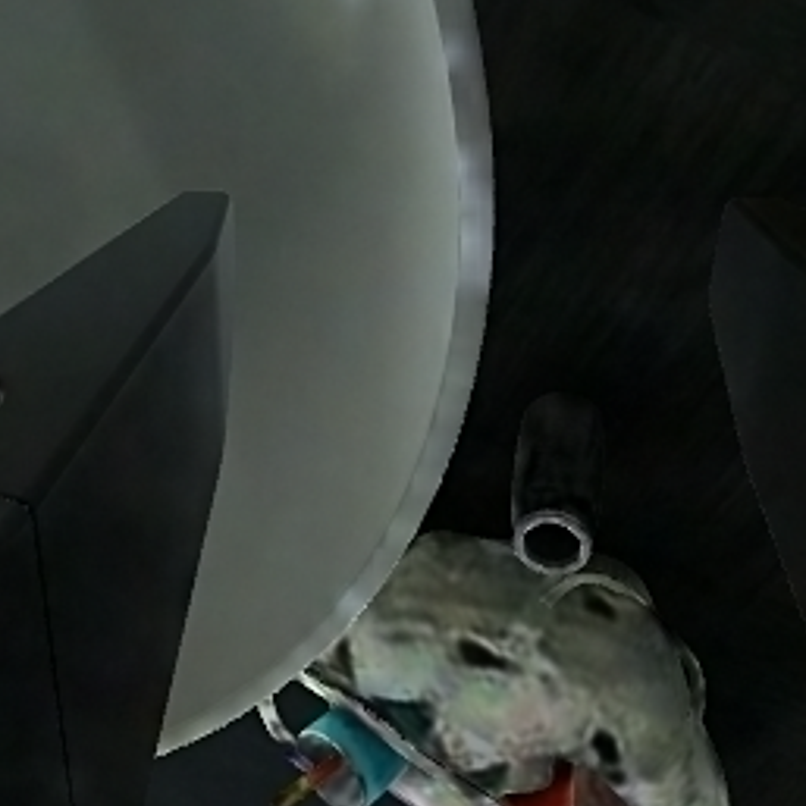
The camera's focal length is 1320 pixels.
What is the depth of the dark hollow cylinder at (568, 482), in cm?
107.9
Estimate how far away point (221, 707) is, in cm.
13.7
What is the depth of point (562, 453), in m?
1.090
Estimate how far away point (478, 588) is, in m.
1.175
